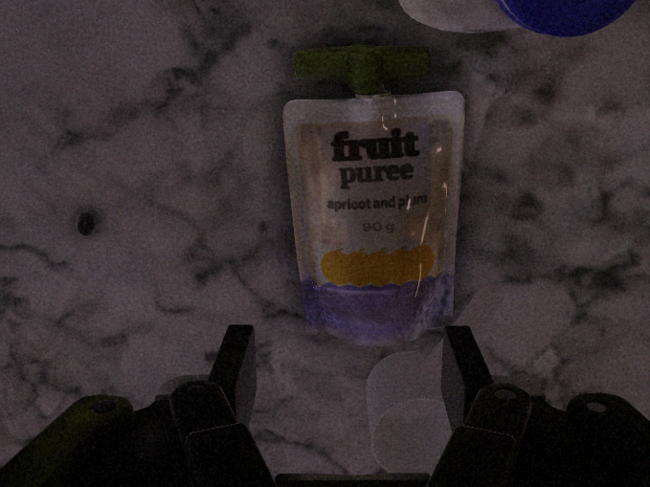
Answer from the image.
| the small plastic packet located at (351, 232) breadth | 0.075 metres |
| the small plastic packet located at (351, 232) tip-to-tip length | 0.113 metres |
